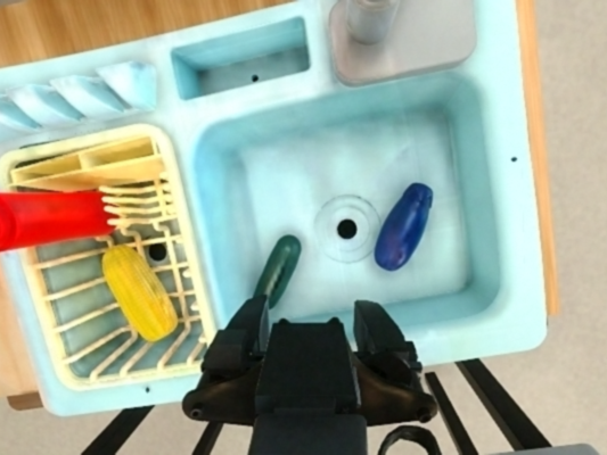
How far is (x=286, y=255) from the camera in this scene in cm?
25.9

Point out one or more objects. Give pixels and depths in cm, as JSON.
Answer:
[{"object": "red ketchup bottle", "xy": [54, 215], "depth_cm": 21.1}, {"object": "yellow corn cob", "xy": [154, 319], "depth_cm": 26.1}, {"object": "dark green cucumber", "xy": [278, 275], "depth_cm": 26.0}, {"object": "yellow dish rack", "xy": [138, 148], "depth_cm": 24.1}]

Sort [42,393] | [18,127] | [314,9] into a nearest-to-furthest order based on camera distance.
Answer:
1. [314,9]
2. [18,127]
3. [42,393]

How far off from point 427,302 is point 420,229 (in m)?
0.07

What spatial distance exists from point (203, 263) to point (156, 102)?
0.381ft

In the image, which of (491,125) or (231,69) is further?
(231,69)

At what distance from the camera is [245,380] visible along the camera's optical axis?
125 millimetres

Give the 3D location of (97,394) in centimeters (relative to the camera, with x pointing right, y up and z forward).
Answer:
(-16.2, -13.2, 25.8)

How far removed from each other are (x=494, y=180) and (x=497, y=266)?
0.06m

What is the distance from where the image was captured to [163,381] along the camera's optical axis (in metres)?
0.25

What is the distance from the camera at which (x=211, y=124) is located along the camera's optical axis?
0.23m

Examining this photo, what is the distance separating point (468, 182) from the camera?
241 millimetres

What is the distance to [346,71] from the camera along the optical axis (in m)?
0.19

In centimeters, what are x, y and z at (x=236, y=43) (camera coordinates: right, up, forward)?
(-4.7, 13.0, 22.4)

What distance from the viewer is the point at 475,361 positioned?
602mm

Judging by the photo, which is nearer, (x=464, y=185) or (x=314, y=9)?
(x=314, y=9)

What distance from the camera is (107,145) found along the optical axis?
22.3 centimetres

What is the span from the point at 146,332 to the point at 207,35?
0.745 feet
